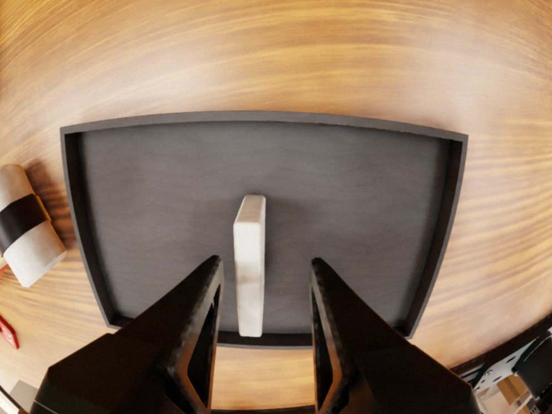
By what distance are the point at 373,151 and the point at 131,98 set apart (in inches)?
4.84

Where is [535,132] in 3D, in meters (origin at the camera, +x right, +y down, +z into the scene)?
(0.185, -0.053, 0.110)

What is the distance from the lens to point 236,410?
19.2 centimetres

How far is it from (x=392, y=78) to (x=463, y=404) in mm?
128

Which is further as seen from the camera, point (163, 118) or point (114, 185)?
point (114, 185)

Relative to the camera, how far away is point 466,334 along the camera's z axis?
16.6 centimetres

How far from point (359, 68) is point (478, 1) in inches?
4.17

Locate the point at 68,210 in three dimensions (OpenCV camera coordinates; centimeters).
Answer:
(-13.2, 0.2, 12.7)

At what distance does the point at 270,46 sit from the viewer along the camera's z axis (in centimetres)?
10.2

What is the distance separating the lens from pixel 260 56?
0.104 m

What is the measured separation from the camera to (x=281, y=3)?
0.311 ft

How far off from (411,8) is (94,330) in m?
0.312

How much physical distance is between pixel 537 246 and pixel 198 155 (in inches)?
10.77

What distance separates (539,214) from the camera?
130 mm

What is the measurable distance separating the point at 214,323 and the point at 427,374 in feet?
0.238

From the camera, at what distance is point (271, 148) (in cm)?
11.3

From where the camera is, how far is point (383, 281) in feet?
0.449

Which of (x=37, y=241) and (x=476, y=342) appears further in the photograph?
(x=476, y=342)

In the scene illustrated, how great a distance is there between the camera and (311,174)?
11.7 cm

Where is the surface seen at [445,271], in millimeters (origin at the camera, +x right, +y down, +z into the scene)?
(112, 43, 142)

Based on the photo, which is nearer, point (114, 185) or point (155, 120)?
point (155, 120)
